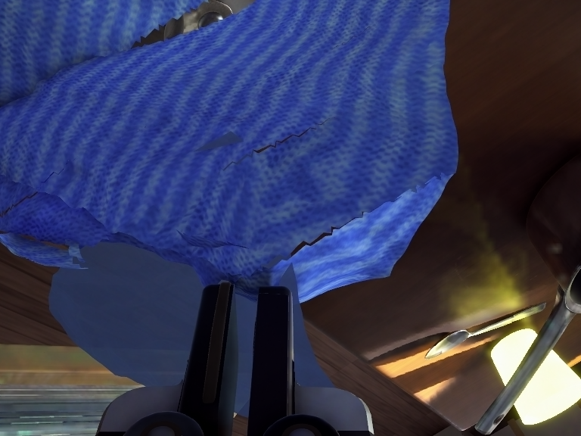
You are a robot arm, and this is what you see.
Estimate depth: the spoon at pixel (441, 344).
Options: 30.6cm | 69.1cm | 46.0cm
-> 69.1cm
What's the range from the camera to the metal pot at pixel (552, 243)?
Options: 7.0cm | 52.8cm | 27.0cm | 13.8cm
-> 52.8cm
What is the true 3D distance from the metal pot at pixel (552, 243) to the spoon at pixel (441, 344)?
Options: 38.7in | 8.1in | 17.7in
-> 8.1in
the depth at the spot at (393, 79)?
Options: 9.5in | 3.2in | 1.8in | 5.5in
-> 5.5in
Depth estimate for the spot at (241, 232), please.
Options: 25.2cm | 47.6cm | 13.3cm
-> 13.3cm
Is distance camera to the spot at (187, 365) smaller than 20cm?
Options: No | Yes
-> Yes
